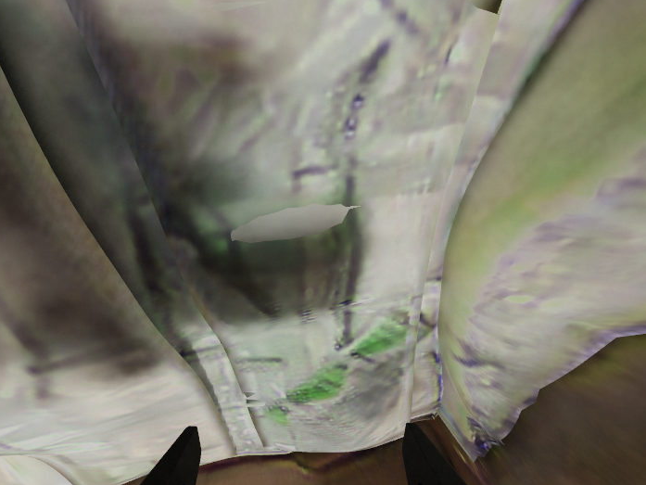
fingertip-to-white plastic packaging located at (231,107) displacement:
Left by 0.9 inches, up by 4.0 inches, forward by 1.6 inches.
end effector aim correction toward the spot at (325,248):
Right by 0.5 inches, up by 1.5 inches.
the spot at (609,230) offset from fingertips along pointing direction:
0.8 inches.
